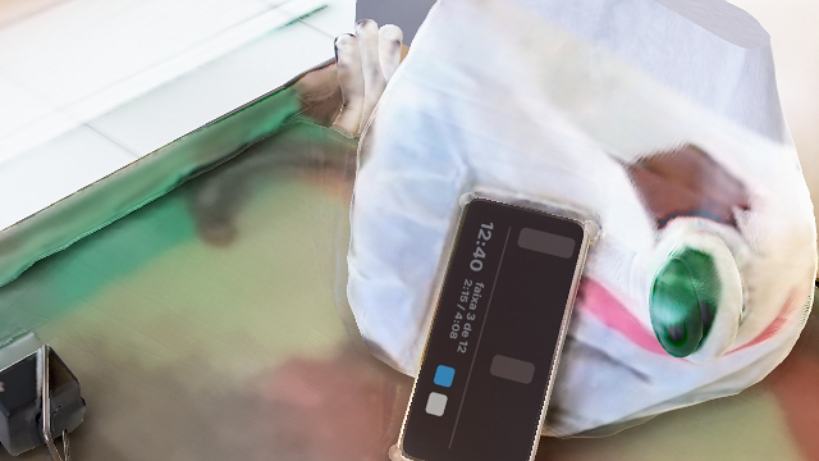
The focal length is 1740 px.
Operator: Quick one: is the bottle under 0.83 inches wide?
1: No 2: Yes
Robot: 1
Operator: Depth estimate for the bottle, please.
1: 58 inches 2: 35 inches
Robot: 2
